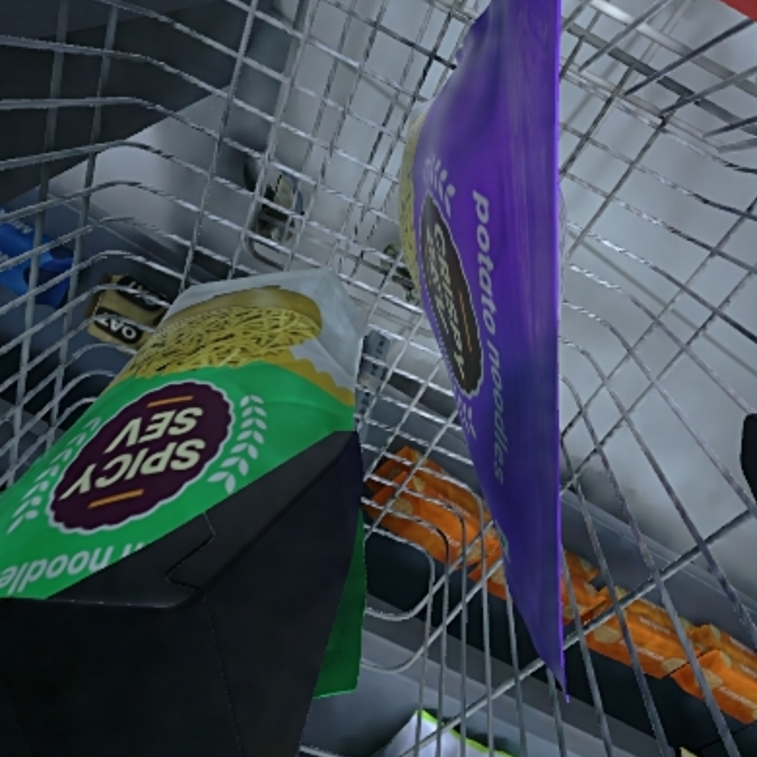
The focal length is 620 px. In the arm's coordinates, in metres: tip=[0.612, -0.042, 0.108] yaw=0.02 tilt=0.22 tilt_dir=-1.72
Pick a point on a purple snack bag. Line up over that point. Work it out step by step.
Purple snack bag: pixel (490, 245)
Spot straight below the gripper: (533, 321)
Offset right in the picture ≈ -0.010 m
Offset up in the picture ≈ 0.008 m
Picture right, in the arm's axes = (cos(yaw), sin(yaw)) = (cos(0.02), sin(0.02)) = (1.000, 0.020)
Picture up, in the arm's axes = (-sin(yaw), cos(yaw)) = (-0.020, 1.000)
Move = offset right × picture right + offset up × picture up = -0.010 × (1.000, 0.020) + 0.008 × (-0.020, 1.000) = (-0.010, 0.008) m
New position = tip + move = (0.612, -0.042) + (-0.010, 0.008) = (0.602, -0.034) m
Length of the move = √((-0.010)² + 0.008²) = 0.013 m
Lined up already (within 0.02 m)? 0.013 < 0.02, so yes
